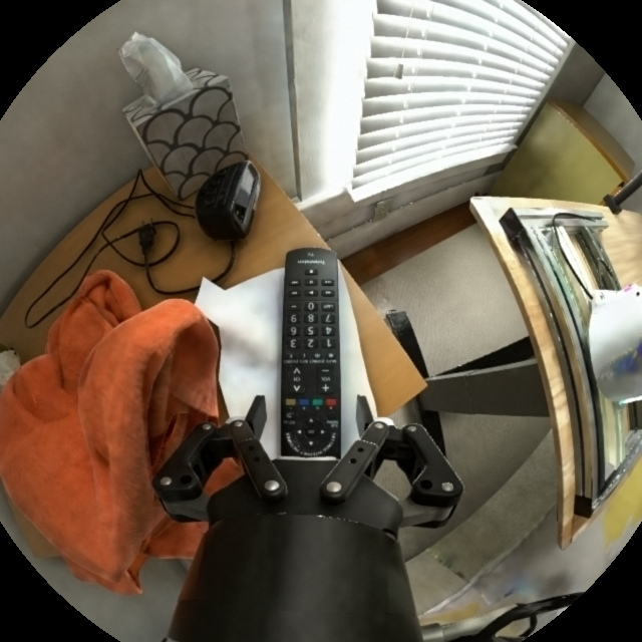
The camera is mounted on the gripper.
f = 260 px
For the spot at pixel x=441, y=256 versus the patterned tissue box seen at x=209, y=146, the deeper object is the spot at pixel x=441, y=256.
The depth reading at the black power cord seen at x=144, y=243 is 25.4 centimetres.
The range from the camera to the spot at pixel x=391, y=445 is 13.4 centimetres.
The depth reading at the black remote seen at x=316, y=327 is 21.3 centimetres.
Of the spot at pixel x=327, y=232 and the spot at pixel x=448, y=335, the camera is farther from the spot at pixel x=448, y=335.
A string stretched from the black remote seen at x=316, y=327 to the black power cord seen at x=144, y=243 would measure 23.4 centimetres.
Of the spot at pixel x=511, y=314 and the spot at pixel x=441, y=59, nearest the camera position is the spot at pixel x=441, y=59.
